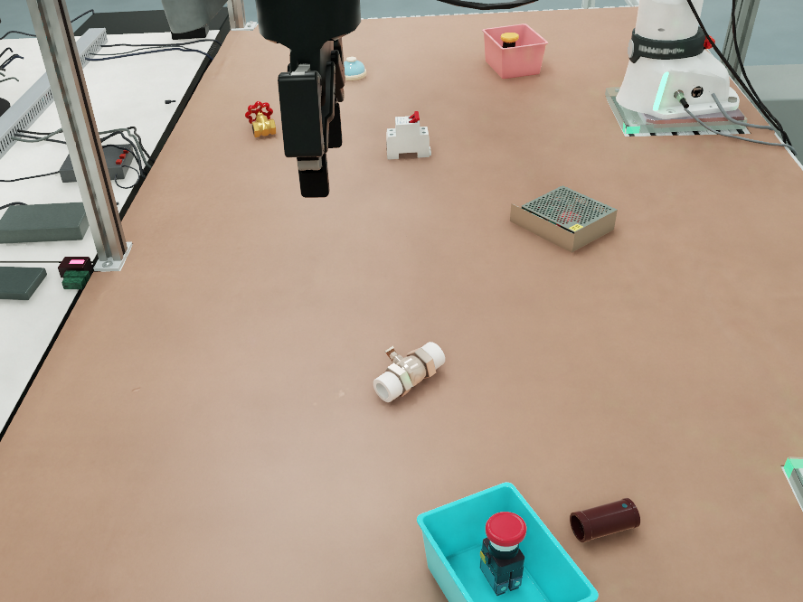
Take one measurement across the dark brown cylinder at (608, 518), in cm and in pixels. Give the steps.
Real size ≈ 7.0 cm
Opposite edges: (571, 529), (638, 510)
Size in the image = √((638 - 571)² + (529 - 510)²) = 70 px
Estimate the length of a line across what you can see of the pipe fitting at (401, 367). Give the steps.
Real size ≈ 10.2 cm
Opposite edges: (373, 387), (435, 344)
Size in the image = √((435 - 373)² + (387 - 344)²) = 75 px
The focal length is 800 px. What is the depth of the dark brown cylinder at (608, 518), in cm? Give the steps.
Depth = focal length × real size / size in the image = 800 × 7.0 / 70 = 80.0 cm
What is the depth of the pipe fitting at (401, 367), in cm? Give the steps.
Depth = focal length × real size / size in the image = 800 × 10.2 / 75 = 108.8 cm
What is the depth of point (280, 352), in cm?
112.1
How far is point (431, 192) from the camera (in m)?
1.439
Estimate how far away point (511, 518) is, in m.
0.759
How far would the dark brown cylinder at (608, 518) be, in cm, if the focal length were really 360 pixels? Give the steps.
Depth = focal length × real size / size in the image = 360 × 7.0 / 70 = 36.0 cm
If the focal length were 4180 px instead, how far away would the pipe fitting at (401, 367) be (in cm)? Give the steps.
Depth = focal length × real size / size in the image = 4180 × 10.2 / 75 = 568.5 cm
